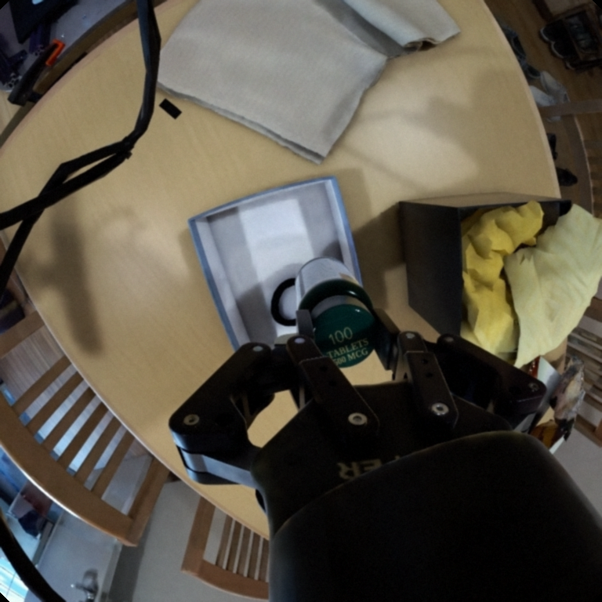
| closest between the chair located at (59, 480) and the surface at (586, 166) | the chair located at (59, 480) |
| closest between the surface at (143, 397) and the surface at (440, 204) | the surface at (440, 204) |
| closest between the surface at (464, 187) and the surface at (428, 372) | the surface at (428, 372) |
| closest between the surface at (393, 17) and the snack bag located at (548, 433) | the surface at (393, 17) |
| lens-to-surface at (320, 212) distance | 10.8 inches |
